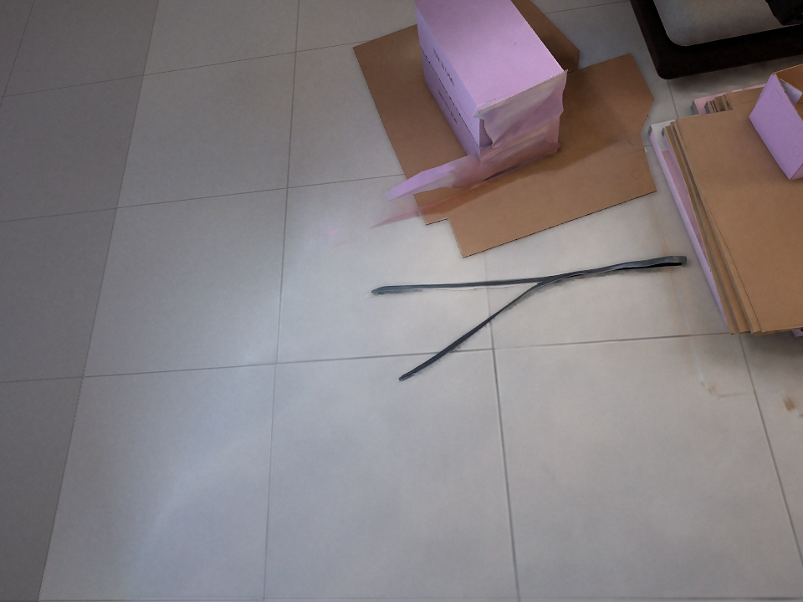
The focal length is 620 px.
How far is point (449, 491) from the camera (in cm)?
101.8
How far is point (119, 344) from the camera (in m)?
1.25
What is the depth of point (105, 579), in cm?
106.1
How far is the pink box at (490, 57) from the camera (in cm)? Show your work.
True size ≈ 19.1 cm
Edges: (443, 85), (534, 32)
Size in pixels = √((534 - 443)² + (85 - 32)²) = 105 px
Distance from the camera = focal length × true size / size in pixels = 620 × 19.1 / 105 = 112.8 cm
